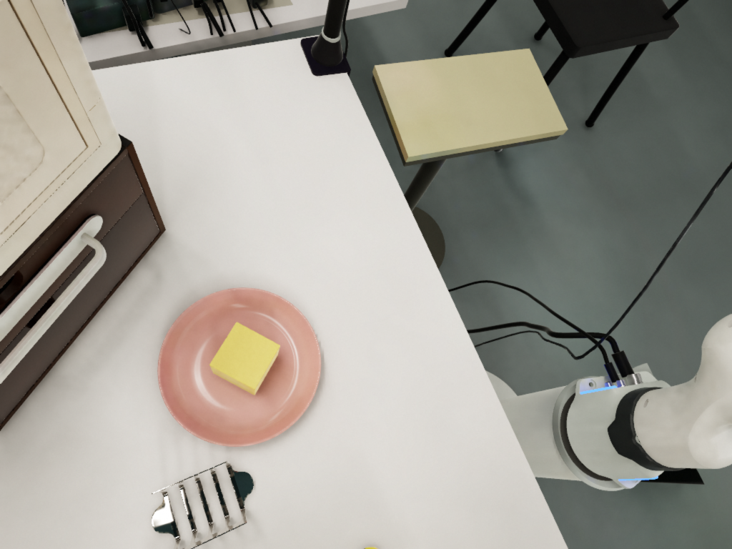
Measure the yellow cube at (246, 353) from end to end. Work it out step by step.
True size ≈ 7.1 cm
Endpoints: (230, 382), (258, 333)
Size in the image = √((258 − 230)² + (382 − 333)²) = 56 px
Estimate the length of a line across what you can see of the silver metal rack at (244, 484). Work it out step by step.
True size ≈ 6.8 cm
Endpoints: (191, 476), (217, 537)
Size in the image = √((217 − 191)² + (537 − 476)²) = 66 px
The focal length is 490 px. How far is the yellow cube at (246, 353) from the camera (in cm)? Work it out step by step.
Distance = focal length × true size / size in the image = 490 × 7.1 / 56 = 62.1 cm
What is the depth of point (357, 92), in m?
1.777
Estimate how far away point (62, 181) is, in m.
0.424
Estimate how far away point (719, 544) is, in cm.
150.0
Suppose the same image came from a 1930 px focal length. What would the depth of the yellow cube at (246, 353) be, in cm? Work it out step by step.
Distance = focal length × true size / size in the image = 1930 × 7.1 / 56 = 244.7 cm
